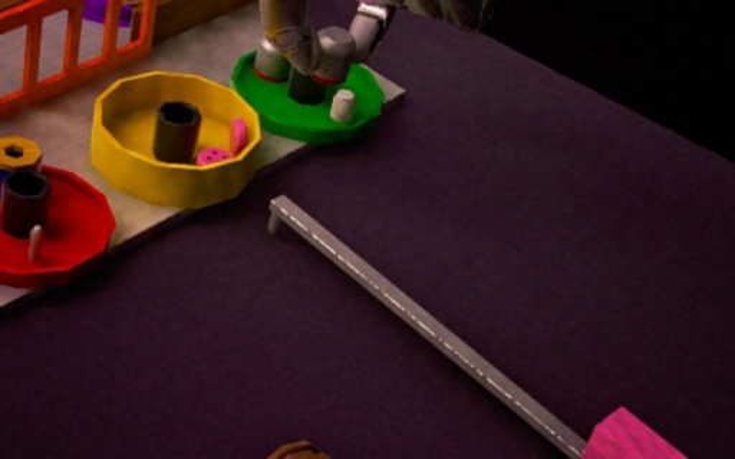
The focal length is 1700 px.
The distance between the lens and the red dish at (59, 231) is 71.9cm.
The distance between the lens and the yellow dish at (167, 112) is 77.1cm.
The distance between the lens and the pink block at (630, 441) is 65.2cm.
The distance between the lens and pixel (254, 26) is 88.2cm.
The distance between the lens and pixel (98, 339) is 68.6cm.
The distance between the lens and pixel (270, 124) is 80.6cm.
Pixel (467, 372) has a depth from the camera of 70.0cm.
